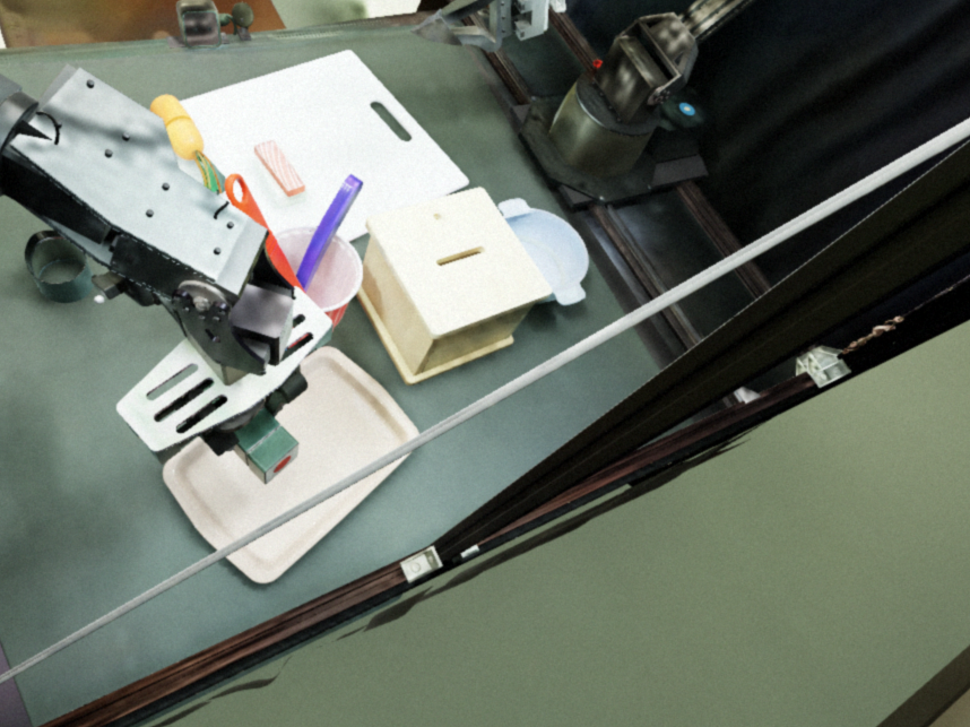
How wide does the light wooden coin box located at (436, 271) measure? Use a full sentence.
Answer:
From the image, the width of the light wooden coin box located at (436, 271) is estimated at 7.2 inches.
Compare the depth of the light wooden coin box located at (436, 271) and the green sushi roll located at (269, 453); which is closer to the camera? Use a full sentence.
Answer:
Of the two, the light wooden coin box located at (436, 271) and the green sushi roll located at (269, 453), the one nearest the camera is the green sushi roll.
